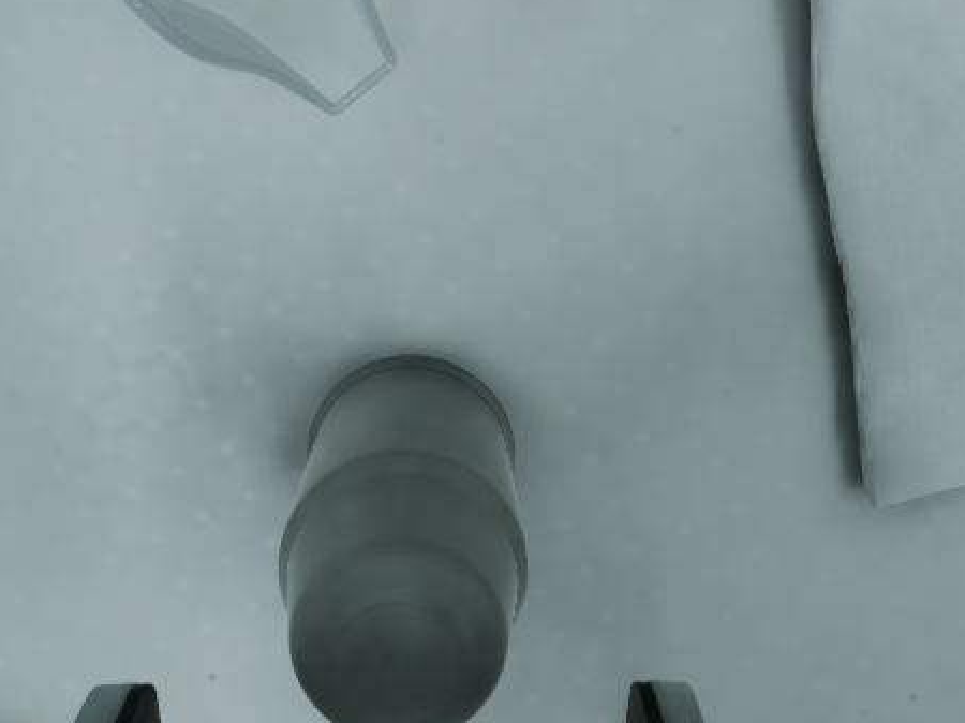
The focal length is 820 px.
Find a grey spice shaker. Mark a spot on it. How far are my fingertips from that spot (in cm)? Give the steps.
Where the fingertips would meet: at (395, 699), depth ≈ 11.1 cm
Grey spice shaker: at (421, 661), depth ≈ 10.7 cm
Ahead = object depth - fingertip depth = 10.7 - 11.1 = -0.4 cm
Right of the fingertips ≈ 0.4 cm
Down from the fingertips ≈ -0.7 cm
Straight-line distance = √(ahead² + right² + down²) = √((-0.4)² + 0.4² + (-0.7)²) = 0.9 cm
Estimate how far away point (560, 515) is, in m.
0.180
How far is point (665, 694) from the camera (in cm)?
9.9
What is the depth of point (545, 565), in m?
0.182
